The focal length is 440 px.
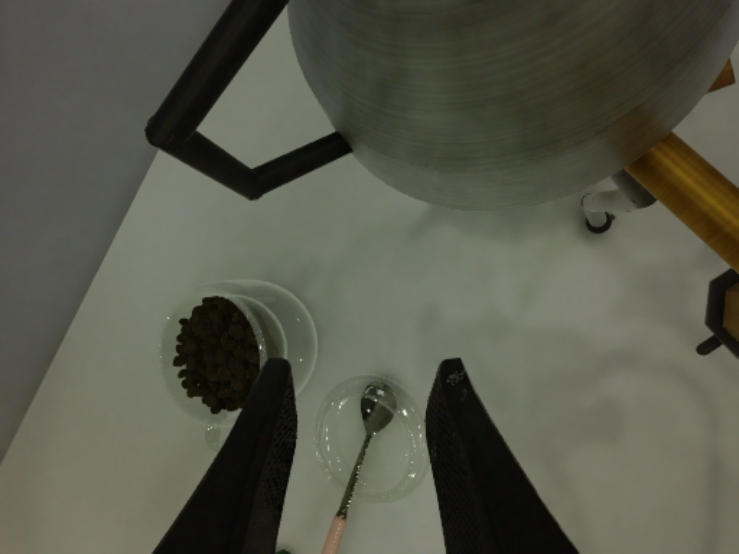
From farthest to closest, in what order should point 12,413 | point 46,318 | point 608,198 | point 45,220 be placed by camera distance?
point 12,413 → point 46,318 → point 45,220 → point 608,198

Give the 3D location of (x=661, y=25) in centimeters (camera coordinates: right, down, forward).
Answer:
(5.0, -4.3, 7.5)

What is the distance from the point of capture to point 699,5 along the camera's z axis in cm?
7.5

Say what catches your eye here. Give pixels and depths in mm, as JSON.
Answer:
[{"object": "pink spoon", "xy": [373, 417], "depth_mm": 309}, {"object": "clear coffee cup", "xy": [273, 329], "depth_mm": 269}]

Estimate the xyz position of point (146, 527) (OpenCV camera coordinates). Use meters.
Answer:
(-0.209, 0.235, 0.413)

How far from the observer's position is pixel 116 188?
411 mm

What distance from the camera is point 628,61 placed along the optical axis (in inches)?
3.04

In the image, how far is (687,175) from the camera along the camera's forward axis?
104 mm

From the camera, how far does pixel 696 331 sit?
9.64 inches

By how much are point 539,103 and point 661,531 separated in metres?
0.282

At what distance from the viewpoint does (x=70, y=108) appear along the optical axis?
33.7 cm

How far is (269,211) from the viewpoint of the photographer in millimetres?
356

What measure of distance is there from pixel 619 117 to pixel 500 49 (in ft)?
0.098

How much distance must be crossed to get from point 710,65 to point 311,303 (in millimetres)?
284

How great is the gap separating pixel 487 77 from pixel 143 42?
0.369 m

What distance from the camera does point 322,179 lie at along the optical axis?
0.336 m

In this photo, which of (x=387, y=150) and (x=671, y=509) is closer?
(x=387, y=150)

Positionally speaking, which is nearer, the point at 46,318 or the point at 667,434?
the point at 667,434
